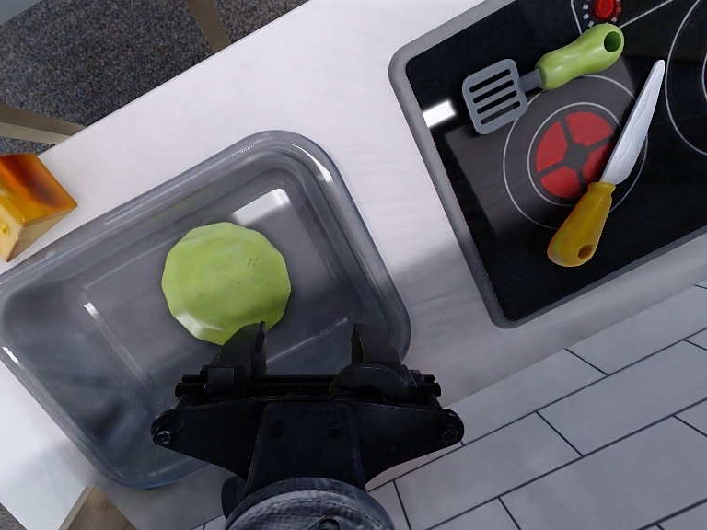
**Question:** Of the spatula seen at (603, 51) and the cheese wedge seen at (21, 202), which has the smaller depth?
**Answer:** The cheese wedge

**Question:** Along the viewing direction, how far away is pixel (370, 160)? Give it in cm. Round it.
**Answer:** ~22 cm

**Question:** what depth is the utensil seen at (589, 216) at
Give it in cm. Round it.
**Answer:** ~23 cm

**Question:** Compare the depth of pixel (161, 112) and the green plate seen at (202, 278); which is closer to the camera?
**Answer:** Pixel (161, 112)

**Question:** Camera distance of pixel (481, 305)? Give it in cm. Round it.
**Answer:** ~25 cm

